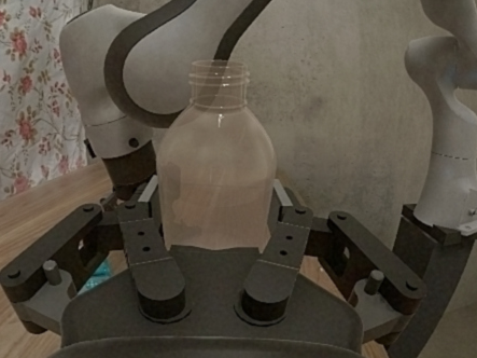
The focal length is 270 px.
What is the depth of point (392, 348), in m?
0.397
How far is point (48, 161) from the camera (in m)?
0.741
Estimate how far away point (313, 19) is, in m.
0.849
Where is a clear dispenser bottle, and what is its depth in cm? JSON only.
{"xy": [218, 127], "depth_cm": 10.7}
